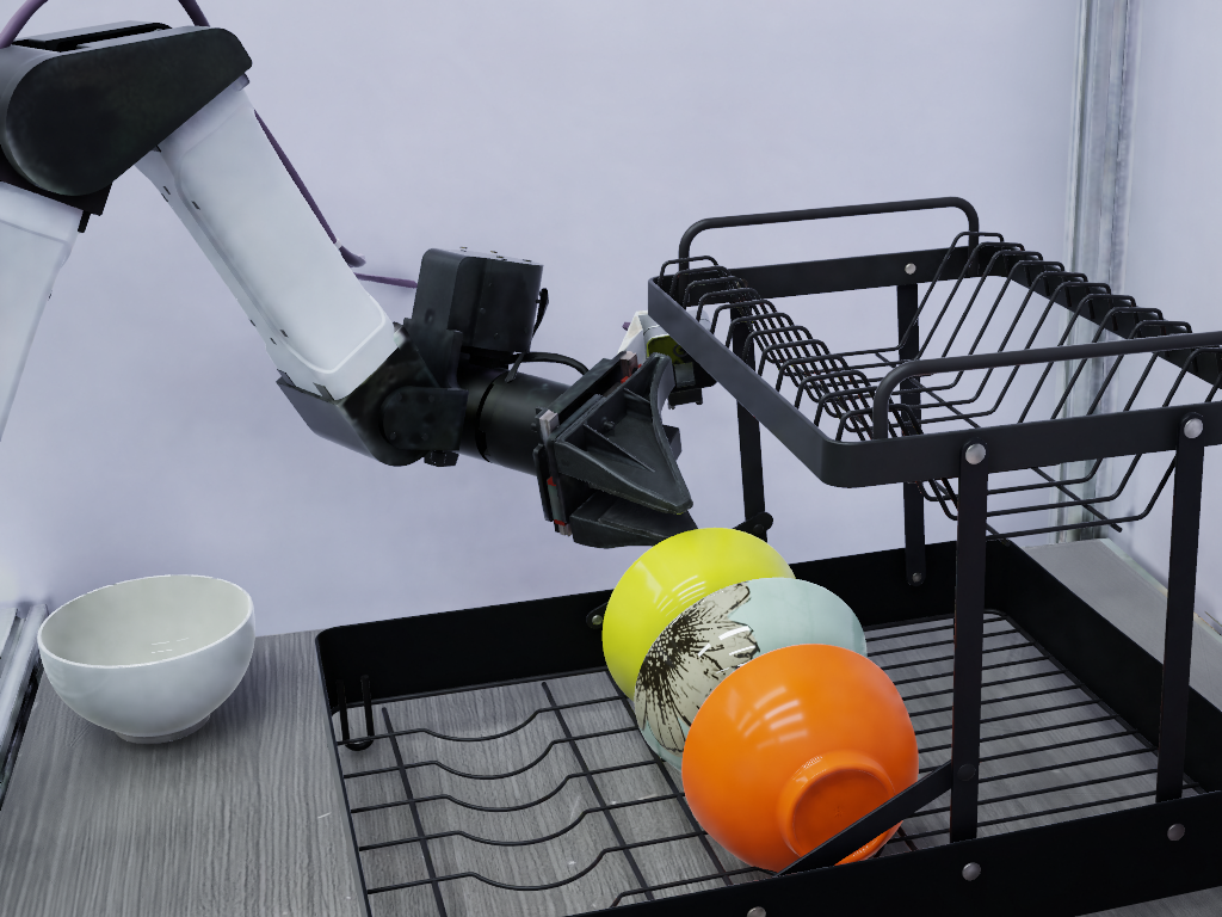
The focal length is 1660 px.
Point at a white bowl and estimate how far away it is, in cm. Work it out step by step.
Position in the image: (150, 664)
Endpoints: (50, 680), (255, 639)
Apparent span = √((255 - 50)² + (680 - 639)²) = 209 px
True span ≈ 11.0 cm
Distance from the camera = focal length × true span / apparent span = 1660 × 11.0 / 209 = 87.4 cm
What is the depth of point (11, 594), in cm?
111.3
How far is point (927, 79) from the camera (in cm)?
110.5
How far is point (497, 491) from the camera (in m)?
1.150
